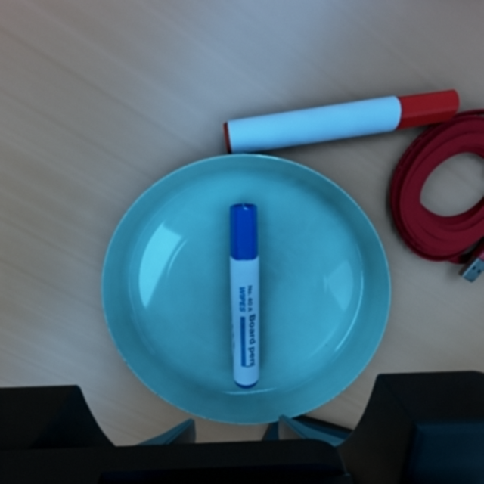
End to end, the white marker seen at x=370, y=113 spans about 94 millimeters.
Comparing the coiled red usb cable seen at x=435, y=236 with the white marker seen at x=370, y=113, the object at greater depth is the coiled red usb cable.
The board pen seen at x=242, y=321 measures 18 millimeters across.
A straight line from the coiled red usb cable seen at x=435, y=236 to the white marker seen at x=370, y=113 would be 88 millimeters long.
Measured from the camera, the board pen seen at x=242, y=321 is 180 millimeters away.
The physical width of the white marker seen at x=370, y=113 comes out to 18 millimeters.
